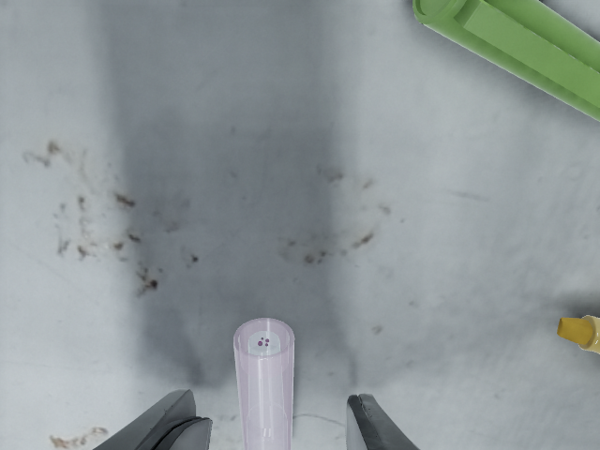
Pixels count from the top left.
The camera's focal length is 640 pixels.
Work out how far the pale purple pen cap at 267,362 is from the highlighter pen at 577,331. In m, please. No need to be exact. about 0.07 m
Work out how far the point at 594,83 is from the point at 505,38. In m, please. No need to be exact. about 0.02 m
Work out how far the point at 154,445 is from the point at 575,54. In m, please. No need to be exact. about 0.09 m
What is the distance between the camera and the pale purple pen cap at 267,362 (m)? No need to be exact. about 0.13 m
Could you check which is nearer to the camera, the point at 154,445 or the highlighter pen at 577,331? the point at 154,445
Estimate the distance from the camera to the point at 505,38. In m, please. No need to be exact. about 0.10 m
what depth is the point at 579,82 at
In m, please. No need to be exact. about 0.10 m
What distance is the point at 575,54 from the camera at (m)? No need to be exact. about 0.10 m
